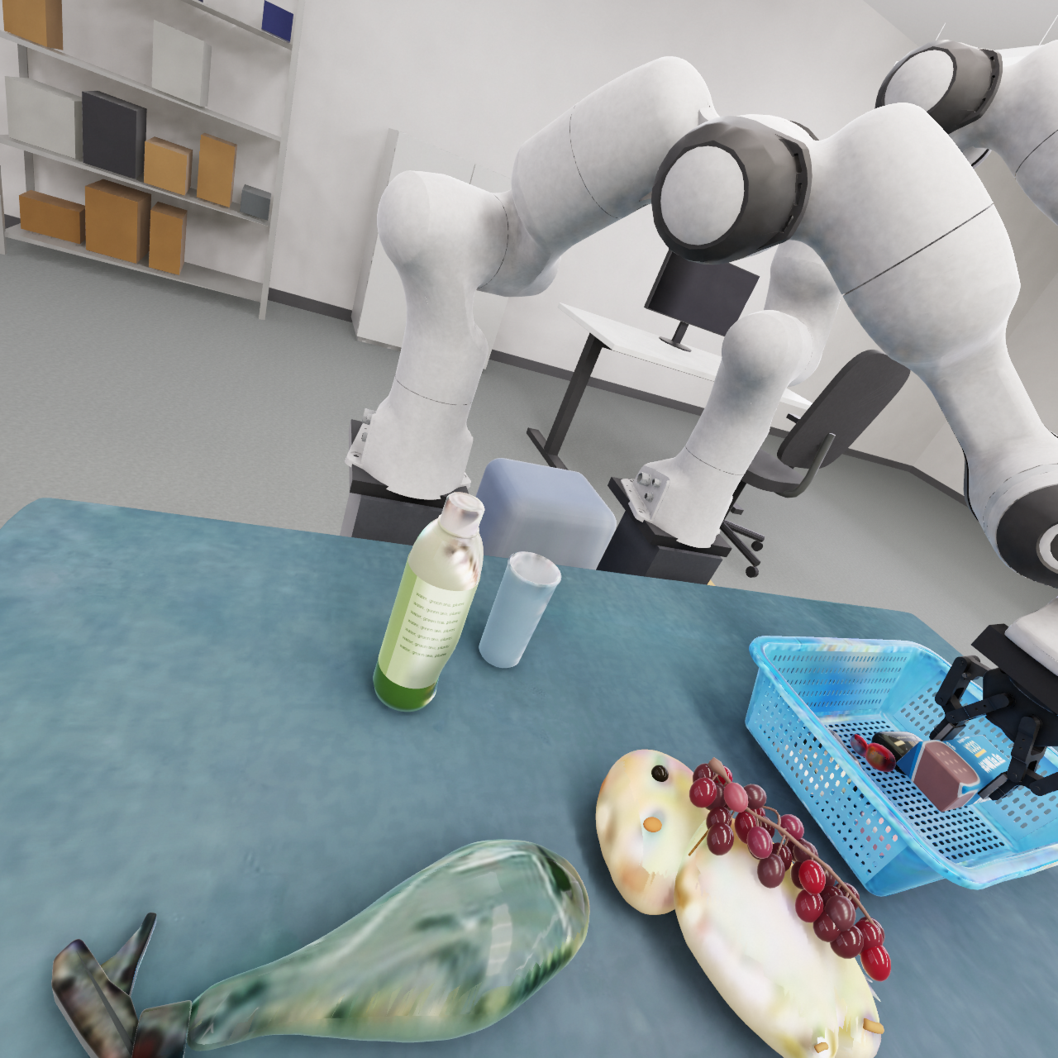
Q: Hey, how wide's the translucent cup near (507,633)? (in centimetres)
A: 5 cm.
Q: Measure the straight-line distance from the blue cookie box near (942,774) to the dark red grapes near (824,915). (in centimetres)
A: 30 cm.
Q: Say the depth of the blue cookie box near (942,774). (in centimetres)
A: 58 cm.
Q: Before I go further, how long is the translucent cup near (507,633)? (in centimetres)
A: 12 cm.
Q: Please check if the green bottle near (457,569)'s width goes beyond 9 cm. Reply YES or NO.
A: NO.
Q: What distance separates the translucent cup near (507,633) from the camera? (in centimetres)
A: 57 cm.
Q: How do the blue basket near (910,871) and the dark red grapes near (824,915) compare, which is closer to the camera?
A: The dark red grapes.
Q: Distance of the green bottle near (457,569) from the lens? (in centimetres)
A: 43 cm.
